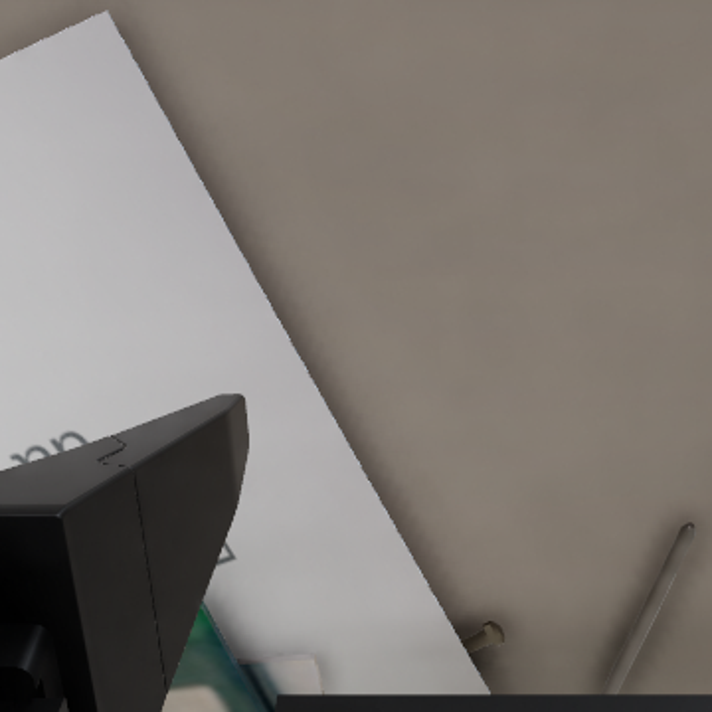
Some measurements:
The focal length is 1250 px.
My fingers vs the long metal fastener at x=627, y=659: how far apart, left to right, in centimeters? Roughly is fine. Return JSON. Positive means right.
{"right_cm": 4}
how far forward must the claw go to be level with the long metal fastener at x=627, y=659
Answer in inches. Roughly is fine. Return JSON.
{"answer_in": 3}
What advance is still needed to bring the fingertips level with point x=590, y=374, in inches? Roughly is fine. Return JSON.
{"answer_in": 3}
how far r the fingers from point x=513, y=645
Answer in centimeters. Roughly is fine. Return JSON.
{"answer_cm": 15}
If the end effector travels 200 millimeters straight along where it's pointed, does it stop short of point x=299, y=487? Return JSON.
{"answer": false}
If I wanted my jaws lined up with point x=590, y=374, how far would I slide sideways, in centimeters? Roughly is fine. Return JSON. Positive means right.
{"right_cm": 2}
